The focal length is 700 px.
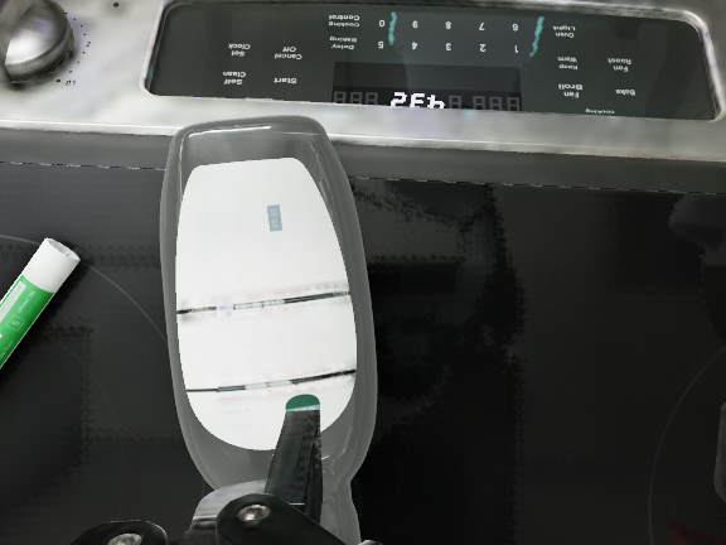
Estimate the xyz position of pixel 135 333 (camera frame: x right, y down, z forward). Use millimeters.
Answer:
(-111, 30, 339)

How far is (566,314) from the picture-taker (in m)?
0.338

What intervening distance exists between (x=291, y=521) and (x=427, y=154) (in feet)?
0.838

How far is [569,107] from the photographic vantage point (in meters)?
0.356

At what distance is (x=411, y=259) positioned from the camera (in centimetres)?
33.9

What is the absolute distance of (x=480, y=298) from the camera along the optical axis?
338mm

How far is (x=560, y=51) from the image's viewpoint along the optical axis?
37.3cm

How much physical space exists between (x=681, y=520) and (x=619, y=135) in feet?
0.603

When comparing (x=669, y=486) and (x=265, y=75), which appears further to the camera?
(x=265, y=75)

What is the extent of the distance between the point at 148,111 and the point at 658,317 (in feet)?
0.868

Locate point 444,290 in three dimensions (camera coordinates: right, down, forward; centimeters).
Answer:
(3.9, 0.9, 33.8)

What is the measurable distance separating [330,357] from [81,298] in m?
0.135

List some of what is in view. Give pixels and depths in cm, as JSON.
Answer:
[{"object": "green marker", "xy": [46, 274], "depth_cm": 32.3}, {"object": "stove knob", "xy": [8, 37], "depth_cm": 33.5}]

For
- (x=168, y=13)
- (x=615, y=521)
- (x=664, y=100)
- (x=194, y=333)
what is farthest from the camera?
(x=168, y=13)

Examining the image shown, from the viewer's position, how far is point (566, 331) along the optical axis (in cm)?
33.7

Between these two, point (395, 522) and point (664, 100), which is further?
point (664, 100)

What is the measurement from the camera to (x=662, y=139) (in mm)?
338

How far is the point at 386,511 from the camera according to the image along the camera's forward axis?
0.337m
